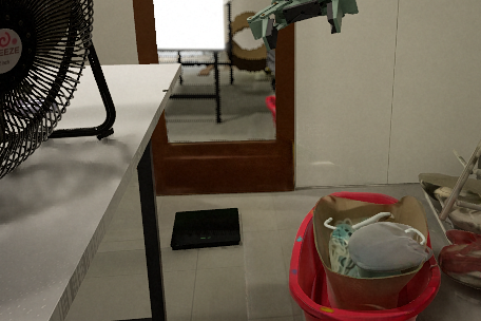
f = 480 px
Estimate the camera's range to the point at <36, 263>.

Approximately 34.8 cm

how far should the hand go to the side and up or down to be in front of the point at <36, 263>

17.9 cm to the left, then 17.0 cm down

